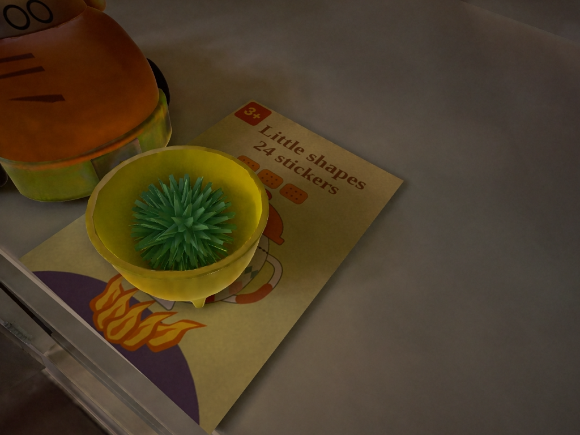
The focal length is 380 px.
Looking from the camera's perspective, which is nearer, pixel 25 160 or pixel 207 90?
pixel 25 160

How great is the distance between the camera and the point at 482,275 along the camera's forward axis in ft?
0.562

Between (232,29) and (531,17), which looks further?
(531,17)

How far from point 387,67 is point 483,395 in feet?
0.713

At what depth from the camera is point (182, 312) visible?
144 millimetres

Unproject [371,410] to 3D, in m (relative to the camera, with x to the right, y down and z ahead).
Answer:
(0.028, 0.067, 0.132)

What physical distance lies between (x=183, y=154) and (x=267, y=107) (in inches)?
3.59

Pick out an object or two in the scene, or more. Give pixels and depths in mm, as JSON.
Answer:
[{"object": "green spiky ball", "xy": [186, 226], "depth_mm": 135}]

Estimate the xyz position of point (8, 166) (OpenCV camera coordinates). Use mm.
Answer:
(-111, -20, 150)

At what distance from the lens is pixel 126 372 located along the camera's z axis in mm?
396

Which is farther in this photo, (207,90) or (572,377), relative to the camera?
(207,90)

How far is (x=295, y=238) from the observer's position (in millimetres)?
170

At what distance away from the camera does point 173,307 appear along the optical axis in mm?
145

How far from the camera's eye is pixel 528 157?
22.6cm

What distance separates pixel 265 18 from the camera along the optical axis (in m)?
0.297

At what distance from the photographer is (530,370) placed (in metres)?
0.147

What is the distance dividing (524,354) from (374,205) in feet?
0.284

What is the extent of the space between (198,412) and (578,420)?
0.135 meters
